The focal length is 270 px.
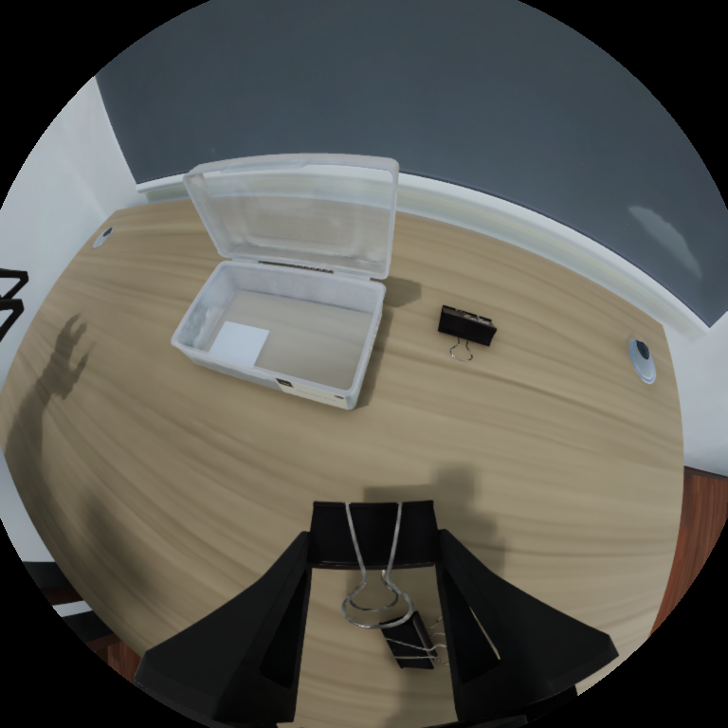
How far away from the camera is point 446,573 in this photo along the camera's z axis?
0.075 m

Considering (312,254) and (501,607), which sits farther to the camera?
(312,254)

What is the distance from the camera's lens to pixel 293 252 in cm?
21.9

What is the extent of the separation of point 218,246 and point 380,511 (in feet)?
0.809

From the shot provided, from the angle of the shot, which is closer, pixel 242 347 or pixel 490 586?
pixel 490 586

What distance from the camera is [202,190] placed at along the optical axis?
0.164 m

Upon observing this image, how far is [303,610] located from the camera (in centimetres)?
6.6

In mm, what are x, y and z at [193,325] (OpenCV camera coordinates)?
(-154, -35, 211)

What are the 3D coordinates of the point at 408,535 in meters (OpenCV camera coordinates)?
(0.017, 0.065, 0.088)

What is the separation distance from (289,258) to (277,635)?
246 millimetres

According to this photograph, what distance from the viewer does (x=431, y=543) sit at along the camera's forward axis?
0.084 meters

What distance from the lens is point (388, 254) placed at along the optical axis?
0.179m

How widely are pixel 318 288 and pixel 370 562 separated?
21.0 cm

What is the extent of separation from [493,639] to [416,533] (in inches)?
2.17

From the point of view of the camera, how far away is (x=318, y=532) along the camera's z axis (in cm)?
9.0

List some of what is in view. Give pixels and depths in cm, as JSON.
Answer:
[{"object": "black binder clip", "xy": [365, 541], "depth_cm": 8.6}, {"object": "clear plastic box", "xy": [326, 213], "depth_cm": 17.7}, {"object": "grey disc", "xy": [638, 360], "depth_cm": 22.1}]

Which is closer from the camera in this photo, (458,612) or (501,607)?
(501,607)

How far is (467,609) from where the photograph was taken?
63 mm
